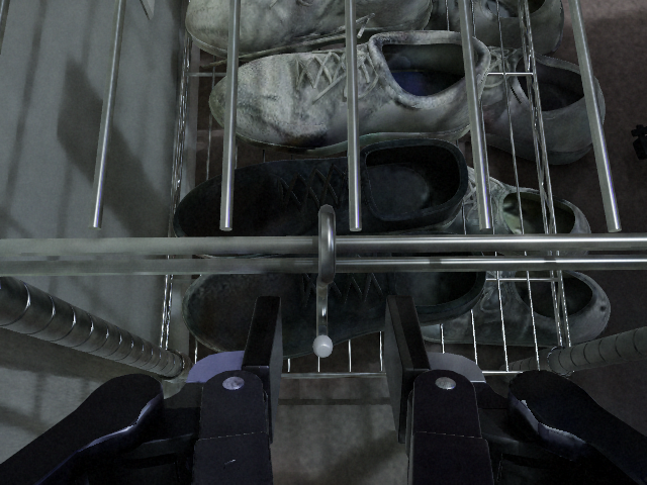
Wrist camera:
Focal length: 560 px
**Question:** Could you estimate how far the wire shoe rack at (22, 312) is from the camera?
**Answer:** Around 24.7 cm.

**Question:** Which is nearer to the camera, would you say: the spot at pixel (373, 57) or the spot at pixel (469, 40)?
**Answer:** The spot at pixel (469, 40), I think.

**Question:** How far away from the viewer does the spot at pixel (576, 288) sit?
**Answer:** The depth is 69.5 cm.

